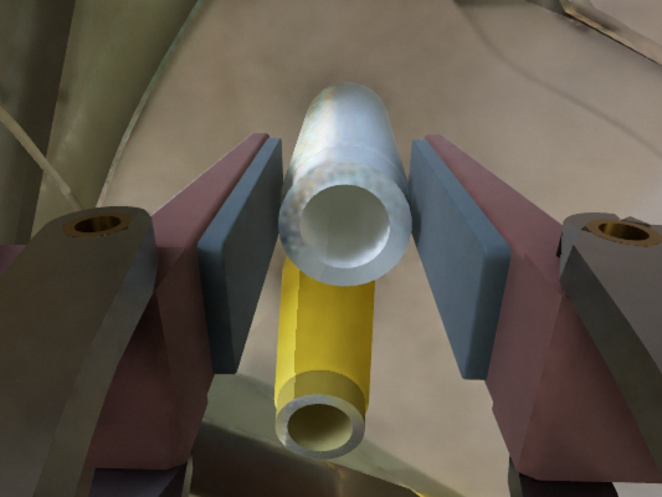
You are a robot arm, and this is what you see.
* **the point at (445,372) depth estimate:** 29.9 cm
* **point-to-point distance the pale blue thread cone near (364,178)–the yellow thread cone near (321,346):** 10.0 cm
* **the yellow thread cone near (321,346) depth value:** 17.4 cm
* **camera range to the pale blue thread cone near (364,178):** 8.8 cm
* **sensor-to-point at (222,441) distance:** 37.7 cm
